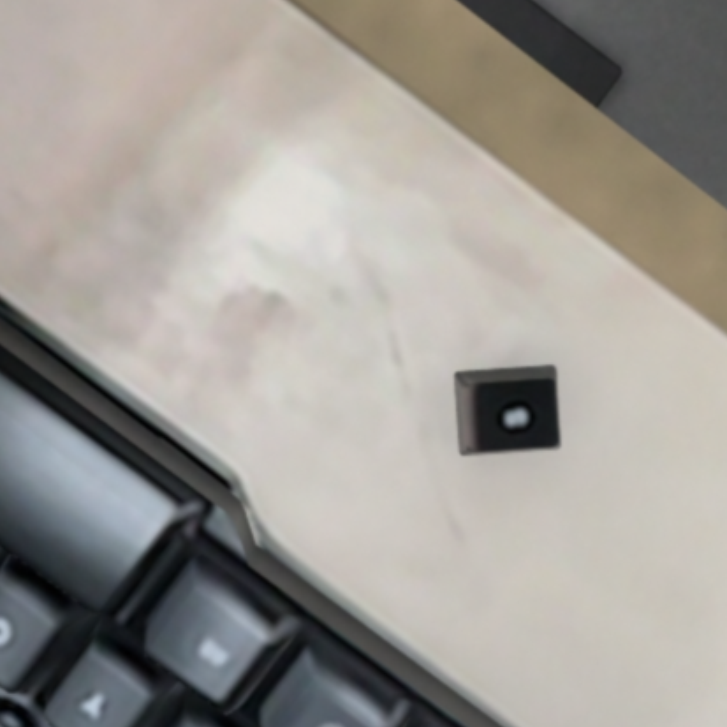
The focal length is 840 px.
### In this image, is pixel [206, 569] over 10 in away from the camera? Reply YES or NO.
NO

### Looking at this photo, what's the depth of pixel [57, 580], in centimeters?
13.0 cm

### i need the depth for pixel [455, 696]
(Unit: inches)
6.0 in

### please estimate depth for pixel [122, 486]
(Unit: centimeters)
13.3 cm

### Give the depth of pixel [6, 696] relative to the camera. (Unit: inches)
5.4 in

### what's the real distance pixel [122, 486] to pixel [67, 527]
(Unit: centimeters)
1.1 cm

